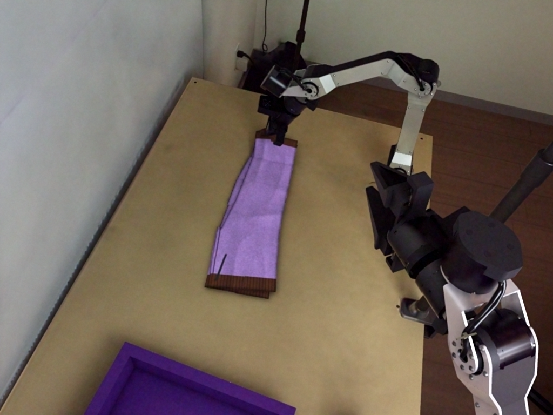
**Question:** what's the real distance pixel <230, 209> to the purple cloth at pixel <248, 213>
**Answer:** 4.6 cm

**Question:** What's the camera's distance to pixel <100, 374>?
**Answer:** 92.7 cm

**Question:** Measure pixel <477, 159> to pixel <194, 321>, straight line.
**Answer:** 204.7 cm

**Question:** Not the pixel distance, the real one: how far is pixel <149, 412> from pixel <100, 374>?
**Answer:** 12.6 cm

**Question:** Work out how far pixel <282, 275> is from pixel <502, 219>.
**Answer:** 50.5 cm

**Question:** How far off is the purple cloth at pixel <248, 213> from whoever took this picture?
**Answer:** 119.3 cm

